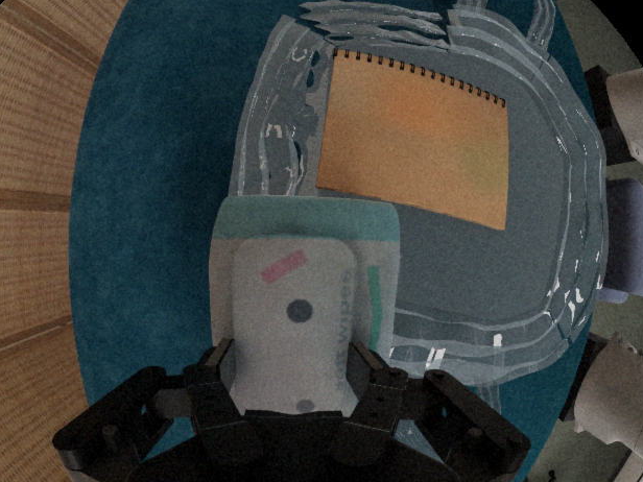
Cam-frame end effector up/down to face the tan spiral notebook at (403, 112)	Up.
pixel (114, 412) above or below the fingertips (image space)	Below.
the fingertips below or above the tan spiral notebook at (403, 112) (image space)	Below.
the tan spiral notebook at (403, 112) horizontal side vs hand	Right.
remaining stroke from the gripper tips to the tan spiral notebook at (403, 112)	85 mm.
